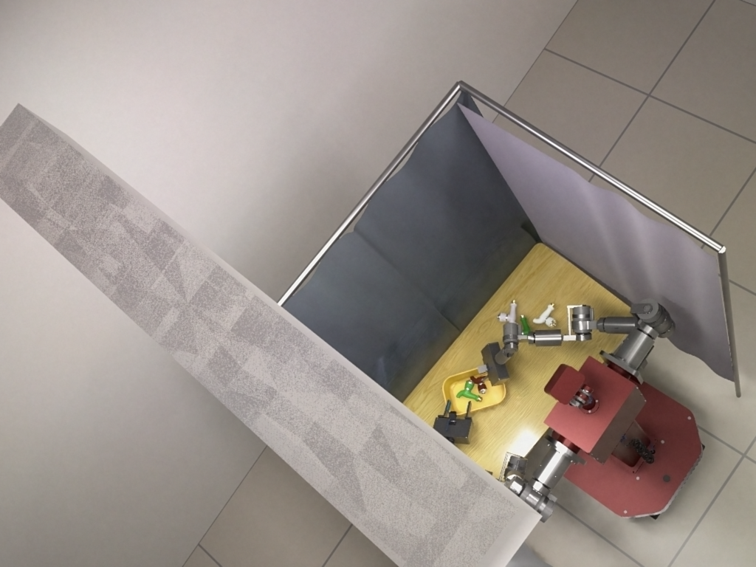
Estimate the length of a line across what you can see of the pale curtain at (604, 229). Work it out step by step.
Actual span ≈ 100.1 cm
Edges: (469, 123), (726, 326)
Span in the image = √((726 − 469)² + (326 − 123)²) = 328 px
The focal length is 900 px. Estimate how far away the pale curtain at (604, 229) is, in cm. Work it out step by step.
Depth = focal length × actual span / span in the image = 900 × 100.1 / 328 = 274.7 cm
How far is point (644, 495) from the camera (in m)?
3.578
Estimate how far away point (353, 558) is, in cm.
428.2
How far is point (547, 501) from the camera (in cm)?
287.4
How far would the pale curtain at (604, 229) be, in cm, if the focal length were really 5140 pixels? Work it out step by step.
Depth = focal length × actual span / span in the image = 5140 × 100.1 / 328 = 1568.6 cm
